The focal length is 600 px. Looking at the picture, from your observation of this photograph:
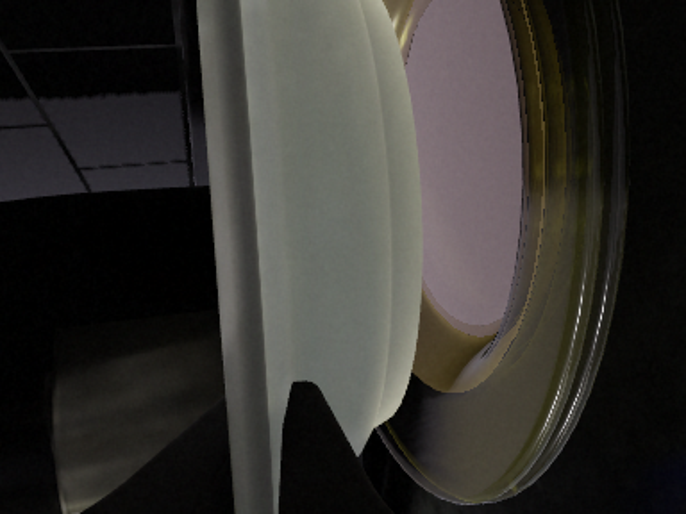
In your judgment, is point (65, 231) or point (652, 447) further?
point (65, 231)

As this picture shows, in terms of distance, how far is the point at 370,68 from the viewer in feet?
0.330

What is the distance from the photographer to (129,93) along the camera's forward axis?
440 mm

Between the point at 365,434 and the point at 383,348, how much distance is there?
0.021m

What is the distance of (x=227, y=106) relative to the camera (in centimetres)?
4.9

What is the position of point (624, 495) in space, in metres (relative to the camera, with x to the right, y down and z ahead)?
(0.078, 0.066, 0.169)

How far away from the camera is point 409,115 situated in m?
0.107

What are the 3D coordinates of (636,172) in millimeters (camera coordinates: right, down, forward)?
(72, -21, 151)

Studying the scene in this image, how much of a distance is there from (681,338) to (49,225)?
389 mm

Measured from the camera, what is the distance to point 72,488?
31.4 cm

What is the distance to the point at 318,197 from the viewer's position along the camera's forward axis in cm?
8.6

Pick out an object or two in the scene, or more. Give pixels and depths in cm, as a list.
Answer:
- round plate (461, 370): 19.7 cm

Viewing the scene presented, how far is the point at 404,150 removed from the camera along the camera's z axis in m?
0.105

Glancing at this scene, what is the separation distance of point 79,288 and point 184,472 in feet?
1.166

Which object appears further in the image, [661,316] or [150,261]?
[150,261]

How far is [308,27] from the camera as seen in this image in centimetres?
9.0

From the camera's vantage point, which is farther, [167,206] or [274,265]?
[167,206]

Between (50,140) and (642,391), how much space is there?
481mm
